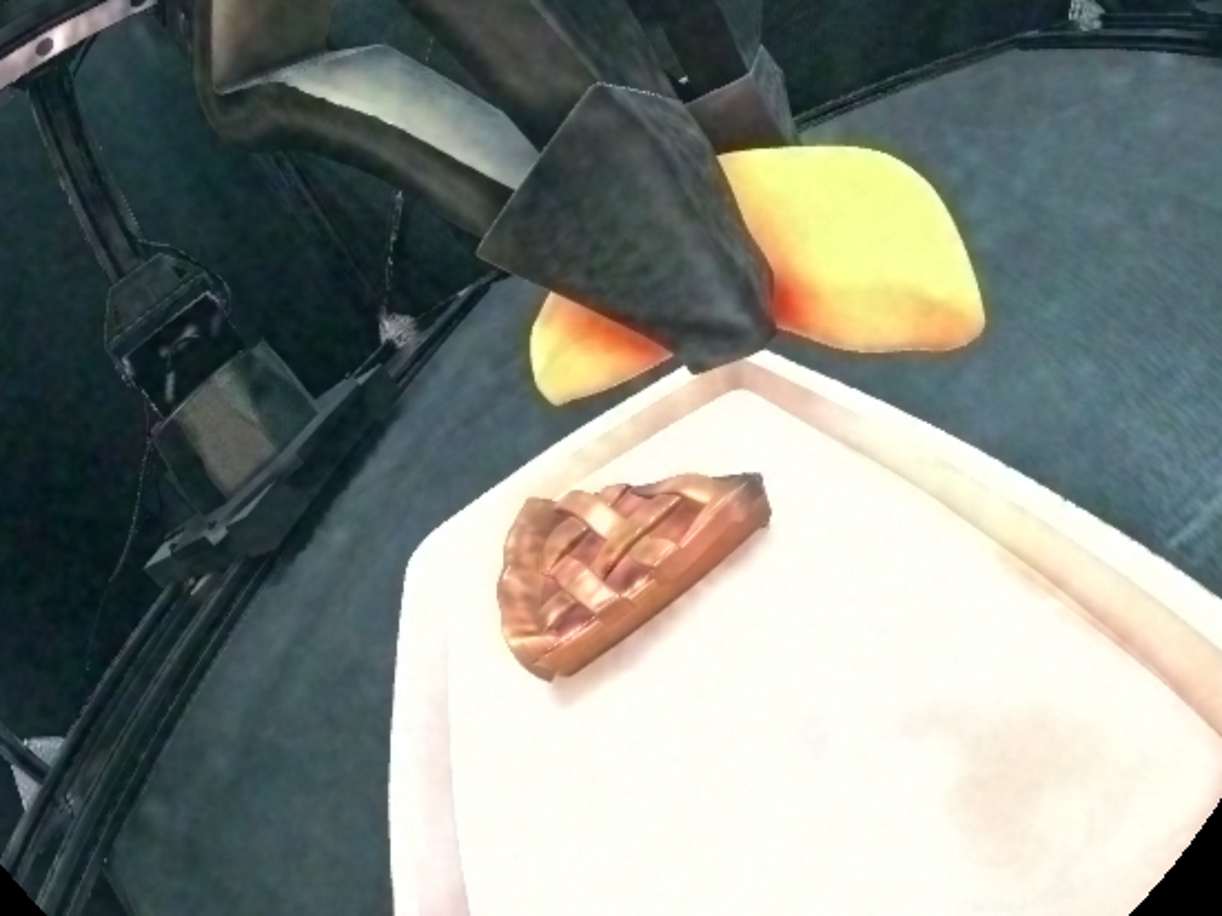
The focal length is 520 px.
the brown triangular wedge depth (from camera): 112 mm
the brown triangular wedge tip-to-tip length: 58 mm
